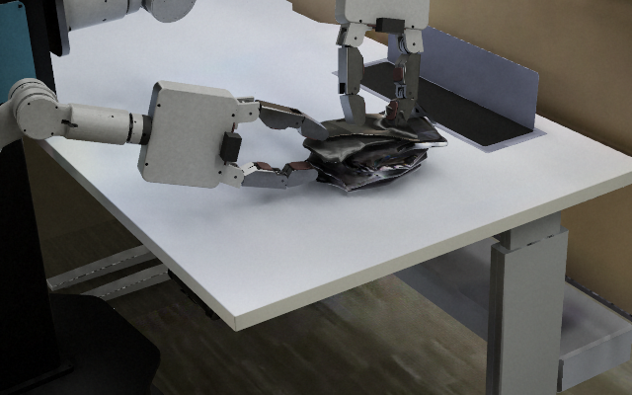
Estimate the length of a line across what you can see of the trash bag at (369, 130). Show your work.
True span ≈ 17.0 cm
Endpoints: (308, 149), (405, 120)
Span in the image = √((405 − 308)² + (149 − 120)²) = 101 px
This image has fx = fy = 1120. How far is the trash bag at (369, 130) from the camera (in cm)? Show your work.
Depth = focal length × true span ÷ span in the image = 1120 × 17.0 ÷ 101 = 188.5 cm
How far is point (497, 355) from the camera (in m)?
1.93
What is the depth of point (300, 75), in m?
2.33
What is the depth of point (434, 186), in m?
1.85
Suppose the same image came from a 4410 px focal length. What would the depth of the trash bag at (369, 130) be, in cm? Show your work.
Depth = focal length × true span ÷ span in the image = 4410 × 17.0 ÷ 101 = 742.3 cm
